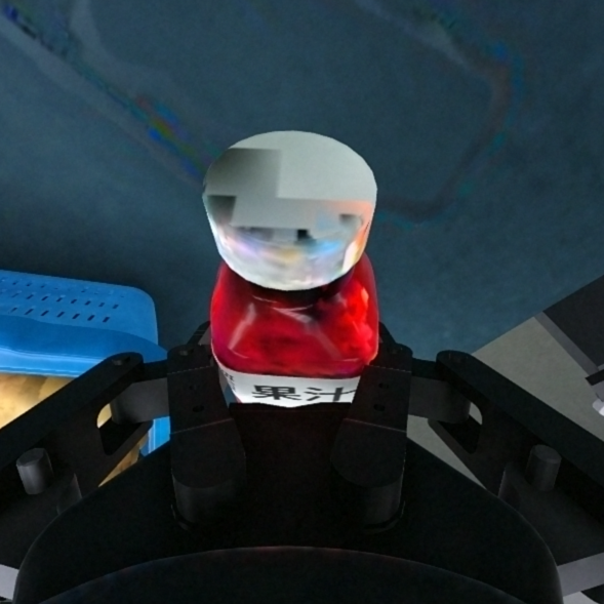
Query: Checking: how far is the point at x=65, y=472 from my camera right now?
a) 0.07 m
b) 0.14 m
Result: a
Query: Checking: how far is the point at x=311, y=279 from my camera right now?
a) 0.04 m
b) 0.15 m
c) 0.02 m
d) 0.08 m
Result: d
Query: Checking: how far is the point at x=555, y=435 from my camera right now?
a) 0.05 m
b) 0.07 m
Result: b
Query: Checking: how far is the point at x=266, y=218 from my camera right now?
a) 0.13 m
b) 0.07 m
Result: b
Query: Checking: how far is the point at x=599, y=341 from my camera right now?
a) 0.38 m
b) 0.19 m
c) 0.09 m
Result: a
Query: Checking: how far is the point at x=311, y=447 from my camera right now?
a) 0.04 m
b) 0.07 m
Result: b
